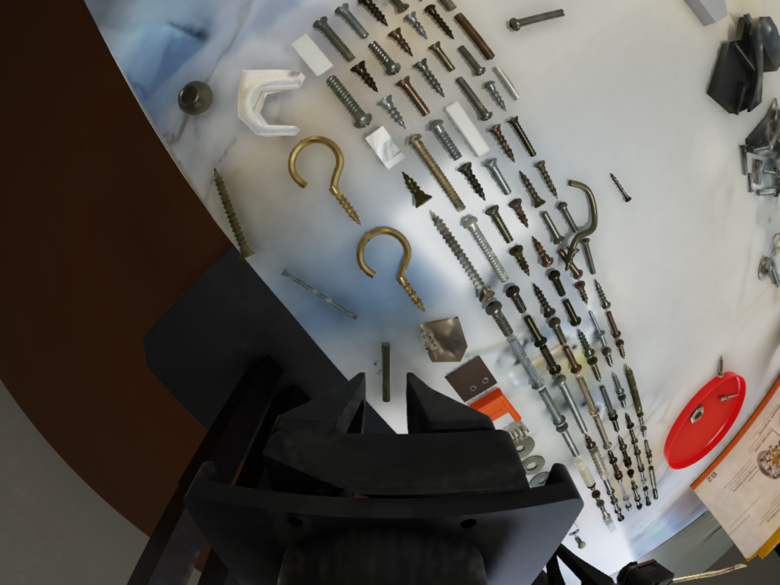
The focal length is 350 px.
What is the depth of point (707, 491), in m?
0.222
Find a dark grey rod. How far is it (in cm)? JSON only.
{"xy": [385, 356], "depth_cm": 17.4}
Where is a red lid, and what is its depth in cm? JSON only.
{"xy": [694, 436], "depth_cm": 21.5}
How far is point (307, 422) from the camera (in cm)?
9.4
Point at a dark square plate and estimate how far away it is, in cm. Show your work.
Pixel: (474, 375)
Edges: (454, 389), (488, 369)
Size in the image = √((488 − 454)² + (389 − 369)²) = 39 px
True size ≈ 2.2 cm
Distance = focal length × true size / size in the image = 350 × 2.2 / 39 = 19.7 cm
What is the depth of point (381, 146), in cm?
14.1
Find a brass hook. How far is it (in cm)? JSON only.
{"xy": [353, 214], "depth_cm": 15.1}
